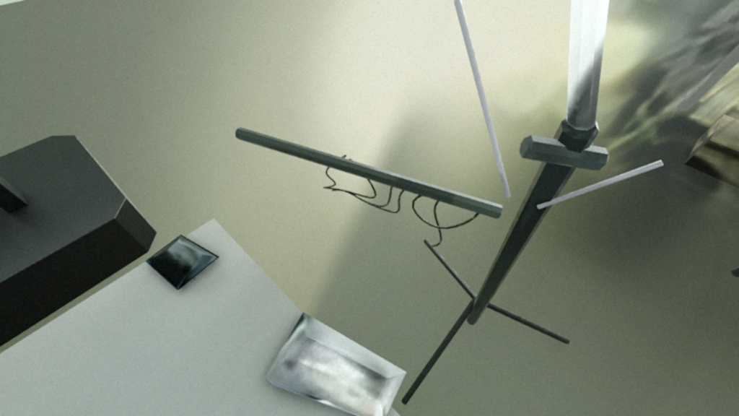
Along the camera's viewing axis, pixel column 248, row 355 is 13 inches out.
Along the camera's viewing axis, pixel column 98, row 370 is 12 inches out.
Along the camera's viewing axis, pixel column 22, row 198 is 42 inches out.
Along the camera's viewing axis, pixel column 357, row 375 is 11 inches out.
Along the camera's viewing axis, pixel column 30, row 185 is 44 inches out.
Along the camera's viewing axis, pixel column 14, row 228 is 39 inches out.
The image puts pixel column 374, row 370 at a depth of 11 inches.
